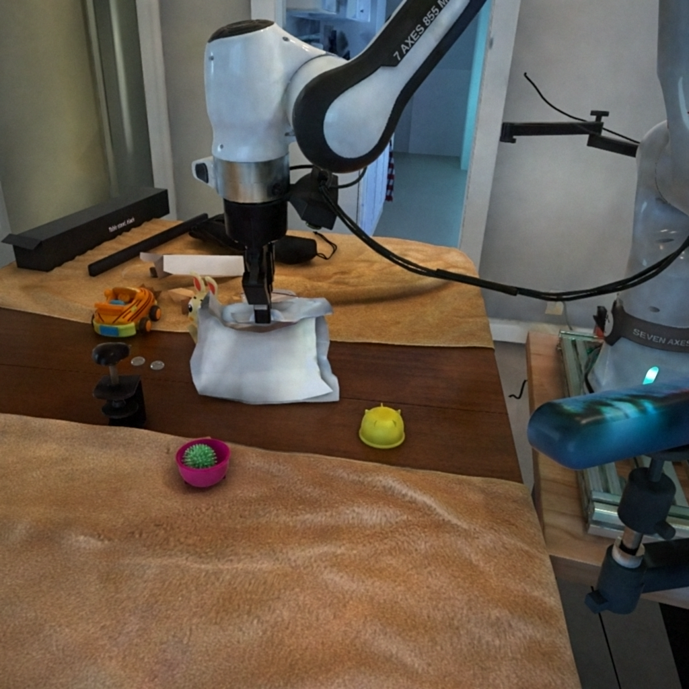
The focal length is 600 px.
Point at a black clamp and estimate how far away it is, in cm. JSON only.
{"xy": [122, 397], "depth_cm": 71.7}
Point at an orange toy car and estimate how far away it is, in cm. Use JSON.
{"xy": [122, 315], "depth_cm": 98.2}
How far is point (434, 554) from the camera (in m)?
0.598
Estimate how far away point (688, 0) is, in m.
0.633
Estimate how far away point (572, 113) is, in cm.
227.8
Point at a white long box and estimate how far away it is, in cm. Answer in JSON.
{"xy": [163, 270], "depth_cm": 114.0}
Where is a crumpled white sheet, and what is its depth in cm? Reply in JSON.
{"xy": [225, 338], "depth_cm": 83.5}
